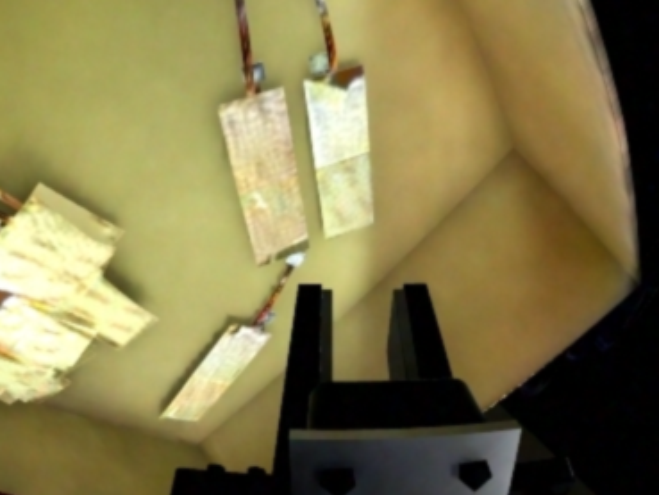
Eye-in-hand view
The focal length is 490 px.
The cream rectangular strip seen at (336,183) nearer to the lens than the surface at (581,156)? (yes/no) no
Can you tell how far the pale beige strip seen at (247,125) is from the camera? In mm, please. Looks like 158 millimeters.
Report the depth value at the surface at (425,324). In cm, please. 12.4 centimeters or so.
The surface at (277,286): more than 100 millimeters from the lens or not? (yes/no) yes
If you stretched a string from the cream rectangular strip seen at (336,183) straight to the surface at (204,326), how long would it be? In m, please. Around 0.086 meters.
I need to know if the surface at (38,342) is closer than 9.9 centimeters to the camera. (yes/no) no
